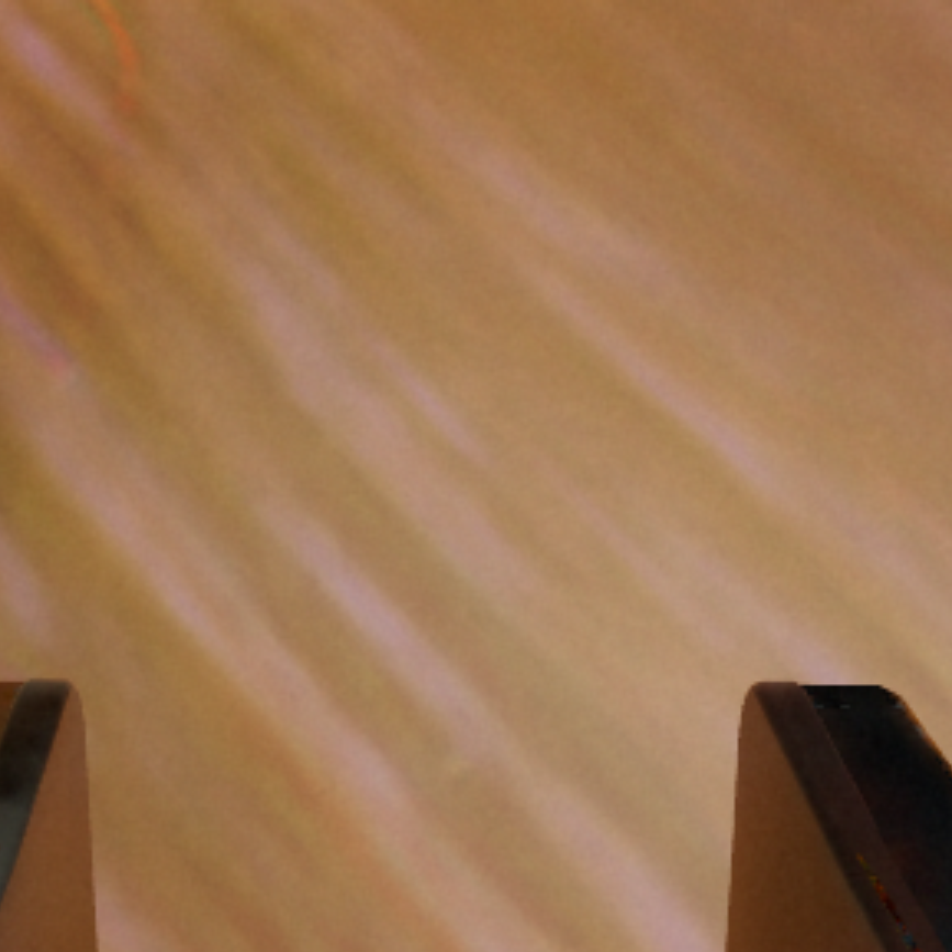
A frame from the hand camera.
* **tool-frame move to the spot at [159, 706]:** 2.4 cm to the left / 3.4 cm down / 9.6 cm forward
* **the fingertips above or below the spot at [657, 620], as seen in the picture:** below
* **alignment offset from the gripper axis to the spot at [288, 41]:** 1.2 cm to the left / 2.9 cm up
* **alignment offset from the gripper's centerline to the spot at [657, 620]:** 2.7 cm to the right / 2.5 cm down
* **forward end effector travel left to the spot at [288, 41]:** 14.7 cm
